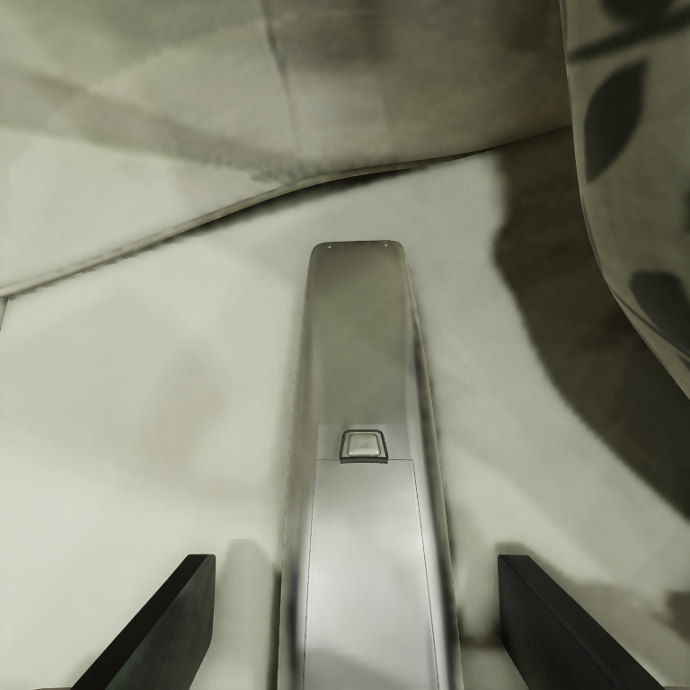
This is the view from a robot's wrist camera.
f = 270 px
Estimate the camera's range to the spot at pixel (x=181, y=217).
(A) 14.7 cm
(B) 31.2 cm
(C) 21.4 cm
(A)

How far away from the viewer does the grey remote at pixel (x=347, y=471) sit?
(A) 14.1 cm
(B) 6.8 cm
(B)

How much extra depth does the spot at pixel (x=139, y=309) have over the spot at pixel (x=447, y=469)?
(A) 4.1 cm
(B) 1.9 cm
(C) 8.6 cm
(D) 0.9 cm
(A)

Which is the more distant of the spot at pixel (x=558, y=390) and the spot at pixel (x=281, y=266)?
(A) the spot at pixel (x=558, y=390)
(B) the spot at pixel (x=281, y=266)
(B)

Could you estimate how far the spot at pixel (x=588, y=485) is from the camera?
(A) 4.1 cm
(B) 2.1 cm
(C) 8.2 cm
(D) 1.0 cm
(C)

